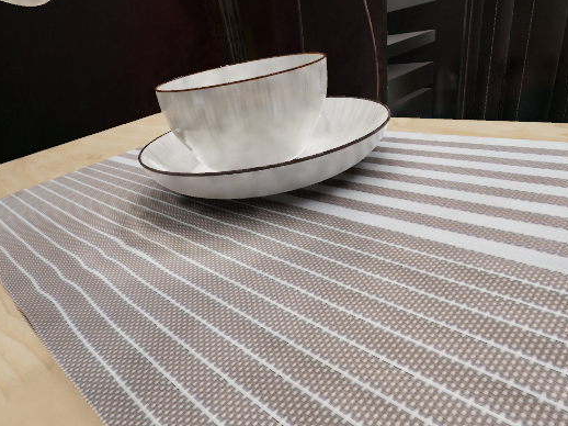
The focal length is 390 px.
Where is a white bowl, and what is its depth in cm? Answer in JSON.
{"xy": [281, 127], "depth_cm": 23.2}
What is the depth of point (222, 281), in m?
0.183
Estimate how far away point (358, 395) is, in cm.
11.8
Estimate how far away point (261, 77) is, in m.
0.212
